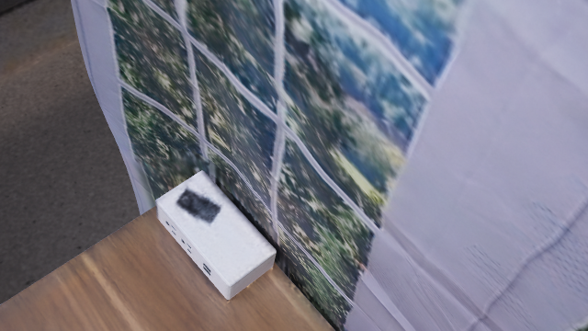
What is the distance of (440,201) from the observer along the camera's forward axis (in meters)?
0.485

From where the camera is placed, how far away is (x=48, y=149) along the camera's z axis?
1936mm

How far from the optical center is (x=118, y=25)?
806 millimetres

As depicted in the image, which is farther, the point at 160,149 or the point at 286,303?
the point at 160,149

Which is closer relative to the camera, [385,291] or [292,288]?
[385,291]

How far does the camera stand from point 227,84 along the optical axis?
0.684 metres

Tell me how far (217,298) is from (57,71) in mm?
1404

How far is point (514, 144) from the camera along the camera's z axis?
0.396 metres

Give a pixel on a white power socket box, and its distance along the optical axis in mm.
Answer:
(186, 217), 858 mm

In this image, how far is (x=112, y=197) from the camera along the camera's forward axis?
6.176 feet

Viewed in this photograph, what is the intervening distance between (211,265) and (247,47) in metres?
0.316

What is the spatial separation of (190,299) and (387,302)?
27.5 centimetres

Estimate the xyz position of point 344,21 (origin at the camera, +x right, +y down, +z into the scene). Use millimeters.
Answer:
(31, -89, 452)

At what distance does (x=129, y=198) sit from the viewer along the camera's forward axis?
1.886m

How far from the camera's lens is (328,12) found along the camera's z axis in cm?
46.1

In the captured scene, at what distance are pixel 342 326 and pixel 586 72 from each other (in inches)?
23.17

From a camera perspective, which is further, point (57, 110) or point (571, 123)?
point (57, 110)

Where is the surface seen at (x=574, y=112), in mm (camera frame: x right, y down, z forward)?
(133, -25, 349)
